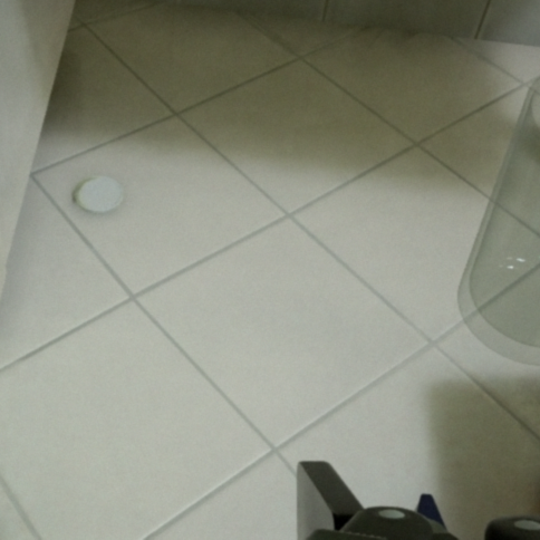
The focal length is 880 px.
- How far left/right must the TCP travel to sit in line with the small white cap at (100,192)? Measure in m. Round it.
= 0.03 to the left
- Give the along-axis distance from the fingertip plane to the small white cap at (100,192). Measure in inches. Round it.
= 13
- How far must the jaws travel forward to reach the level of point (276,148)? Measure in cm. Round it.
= 36
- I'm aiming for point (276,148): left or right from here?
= right
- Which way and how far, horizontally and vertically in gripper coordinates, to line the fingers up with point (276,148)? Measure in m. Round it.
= 0.08 to the right / 0.11 up
